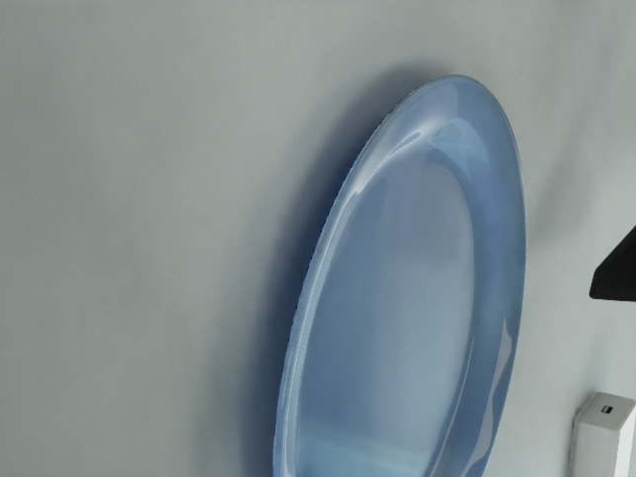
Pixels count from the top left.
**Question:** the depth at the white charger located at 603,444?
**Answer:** Around 50.7 centimetres.

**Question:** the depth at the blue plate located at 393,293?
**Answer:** Around 25.6 centimetres.

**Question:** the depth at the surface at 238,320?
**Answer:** Around 19.3 centimetres.

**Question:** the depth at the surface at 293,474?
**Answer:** Around 20.1 centimetres.

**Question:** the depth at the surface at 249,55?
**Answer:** Around 18.2 centimetres.

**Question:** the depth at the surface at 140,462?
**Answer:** Around 17.1 centimetres.

